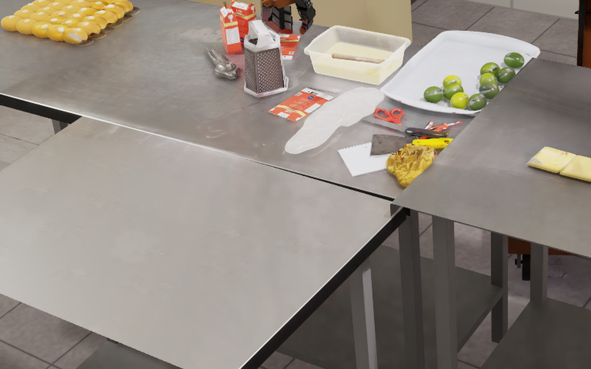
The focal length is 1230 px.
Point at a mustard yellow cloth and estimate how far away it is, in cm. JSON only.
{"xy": [407, 170], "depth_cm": 302.0}
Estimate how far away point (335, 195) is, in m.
3.016
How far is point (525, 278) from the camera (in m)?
4.111
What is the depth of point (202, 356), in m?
2.550
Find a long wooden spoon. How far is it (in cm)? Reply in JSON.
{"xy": [357, 58], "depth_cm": 329.5}
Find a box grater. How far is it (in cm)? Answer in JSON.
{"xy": [271, 69], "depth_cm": 345.0}
